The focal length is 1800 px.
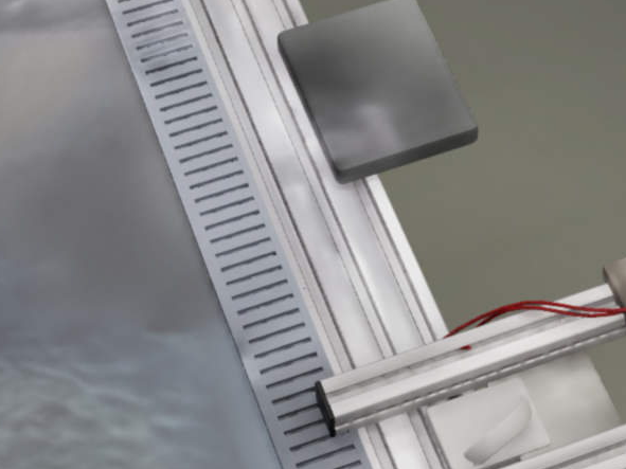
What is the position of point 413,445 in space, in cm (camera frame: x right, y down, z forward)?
(6.7, 14.0, 119.5)

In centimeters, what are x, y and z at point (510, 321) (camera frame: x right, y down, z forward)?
(13.2, 5.8, 120.5)

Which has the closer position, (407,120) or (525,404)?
(525,404)

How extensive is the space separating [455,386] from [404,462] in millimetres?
61

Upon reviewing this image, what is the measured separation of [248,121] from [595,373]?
1.087 feet

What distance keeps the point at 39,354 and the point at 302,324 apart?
18.1 cm

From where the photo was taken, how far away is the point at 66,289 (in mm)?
1267

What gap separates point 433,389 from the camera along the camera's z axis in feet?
3.901

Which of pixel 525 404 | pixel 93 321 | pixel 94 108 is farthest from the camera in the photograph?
pixel 94 108

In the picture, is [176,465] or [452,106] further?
[452,106]

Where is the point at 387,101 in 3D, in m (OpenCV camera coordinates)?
(0.054, -0.098, 1.318)

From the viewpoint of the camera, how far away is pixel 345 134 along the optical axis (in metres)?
1.304

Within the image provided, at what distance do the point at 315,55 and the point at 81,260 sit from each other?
0.767ft

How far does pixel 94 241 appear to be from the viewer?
128.6cm

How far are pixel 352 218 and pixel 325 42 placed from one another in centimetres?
14.6

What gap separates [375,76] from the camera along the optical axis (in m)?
1.331

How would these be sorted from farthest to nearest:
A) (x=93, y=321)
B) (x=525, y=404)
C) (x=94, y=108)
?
(x=94, y=108)
(x=93, y=321)
(x=525, y=404)

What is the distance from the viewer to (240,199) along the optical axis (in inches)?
50.94

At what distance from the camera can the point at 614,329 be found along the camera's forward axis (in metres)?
1.224

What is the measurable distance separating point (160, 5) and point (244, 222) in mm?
211

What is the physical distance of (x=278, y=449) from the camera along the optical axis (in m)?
1.189

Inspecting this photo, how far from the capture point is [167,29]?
1.378 meters

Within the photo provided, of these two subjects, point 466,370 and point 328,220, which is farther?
point 328,220
